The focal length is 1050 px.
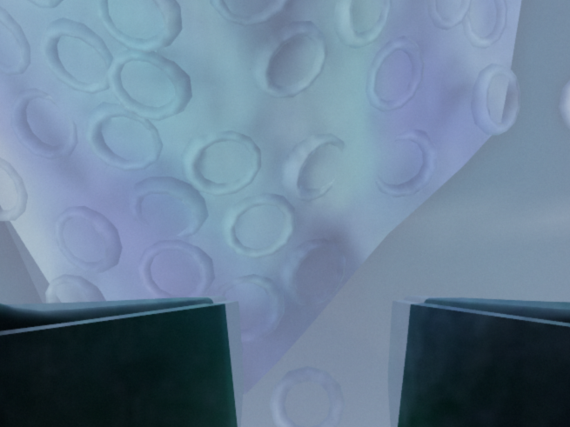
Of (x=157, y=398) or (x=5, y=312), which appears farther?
(x=157, y=398)

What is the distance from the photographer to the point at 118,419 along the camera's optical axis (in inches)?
1.92

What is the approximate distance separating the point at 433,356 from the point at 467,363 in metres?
0.012

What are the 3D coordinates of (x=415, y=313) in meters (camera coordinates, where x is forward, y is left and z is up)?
(0.078, -0.010, -0.007)

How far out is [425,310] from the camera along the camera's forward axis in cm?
7.3

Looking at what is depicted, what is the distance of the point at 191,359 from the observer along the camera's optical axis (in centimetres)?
6.9

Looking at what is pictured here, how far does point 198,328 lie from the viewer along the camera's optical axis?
0.071 m

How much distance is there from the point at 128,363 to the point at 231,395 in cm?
4.2

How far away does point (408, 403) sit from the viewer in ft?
0.276

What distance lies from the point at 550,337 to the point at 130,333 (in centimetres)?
2.1

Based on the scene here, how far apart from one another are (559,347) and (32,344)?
19mm

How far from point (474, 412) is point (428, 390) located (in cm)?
1.7

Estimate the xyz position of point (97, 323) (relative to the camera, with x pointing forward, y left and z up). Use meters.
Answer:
(0.044, 0.008, -0.005)

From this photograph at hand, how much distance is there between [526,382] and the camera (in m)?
0.044

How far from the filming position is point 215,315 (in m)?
0.079

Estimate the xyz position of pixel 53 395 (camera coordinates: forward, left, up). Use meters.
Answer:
(0.038, 0.008, -0.007)

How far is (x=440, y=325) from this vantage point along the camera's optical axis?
6.7 cm

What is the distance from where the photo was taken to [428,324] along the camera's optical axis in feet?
0.236

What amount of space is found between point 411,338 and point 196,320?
19 millimetres
